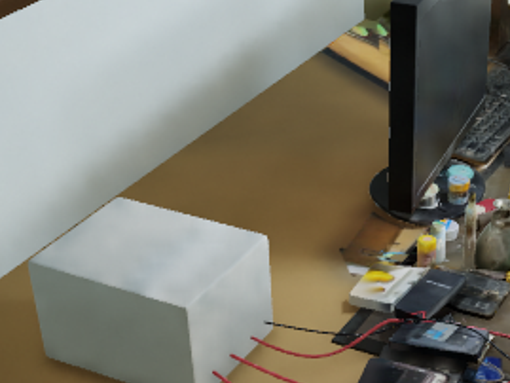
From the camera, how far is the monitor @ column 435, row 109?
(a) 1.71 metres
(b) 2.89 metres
(a)
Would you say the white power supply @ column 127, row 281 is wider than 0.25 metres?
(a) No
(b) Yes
(b)
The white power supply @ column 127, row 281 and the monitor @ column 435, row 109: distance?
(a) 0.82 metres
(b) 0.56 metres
(b)
